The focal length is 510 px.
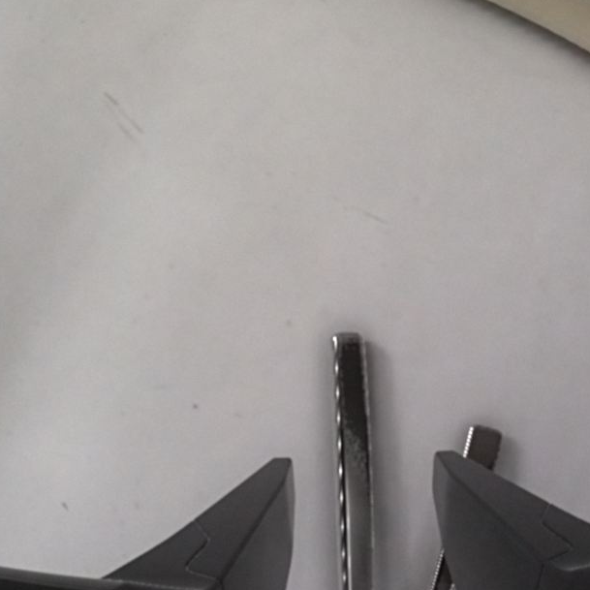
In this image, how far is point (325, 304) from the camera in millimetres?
159

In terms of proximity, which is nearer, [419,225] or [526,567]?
[526,567]

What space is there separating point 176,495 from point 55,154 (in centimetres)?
13.2

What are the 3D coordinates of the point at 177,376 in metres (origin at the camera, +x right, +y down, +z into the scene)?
(-0.037, 0.025, 0.158)

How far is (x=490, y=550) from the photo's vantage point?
0.067 metres

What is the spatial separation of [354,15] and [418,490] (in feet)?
0.563

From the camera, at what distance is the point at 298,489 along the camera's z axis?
0.490 ft

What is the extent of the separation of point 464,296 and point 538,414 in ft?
0.147

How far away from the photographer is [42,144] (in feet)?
0.585

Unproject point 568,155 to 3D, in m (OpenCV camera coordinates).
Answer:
(0.096, -0.053, 0.162)

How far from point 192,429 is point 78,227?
0.268 feet

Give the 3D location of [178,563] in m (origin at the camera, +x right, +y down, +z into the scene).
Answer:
(-0.015, 0.034, 0.058)

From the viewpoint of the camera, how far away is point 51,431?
15.9 centimetres

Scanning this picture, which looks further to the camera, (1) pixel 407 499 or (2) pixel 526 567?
(1) pixel 407 499

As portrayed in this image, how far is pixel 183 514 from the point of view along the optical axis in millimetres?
151

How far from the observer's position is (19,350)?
165 mm

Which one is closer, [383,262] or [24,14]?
[383,262]

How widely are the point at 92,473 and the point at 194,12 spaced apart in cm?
17.7

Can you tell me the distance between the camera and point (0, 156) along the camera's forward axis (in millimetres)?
180

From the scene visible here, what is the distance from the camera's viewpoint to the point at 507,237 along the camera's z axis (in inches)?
6.22

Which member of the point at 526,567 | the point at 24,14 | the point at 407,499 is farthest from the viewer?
the point at 24,14

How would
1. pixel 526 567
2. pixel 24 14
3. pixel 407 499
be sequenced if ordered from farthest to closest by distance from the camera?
1. pixel 24 14
2. pixel 407 499
3. pixel 526 567

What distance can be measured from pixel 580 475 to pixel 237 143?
0.526 feet
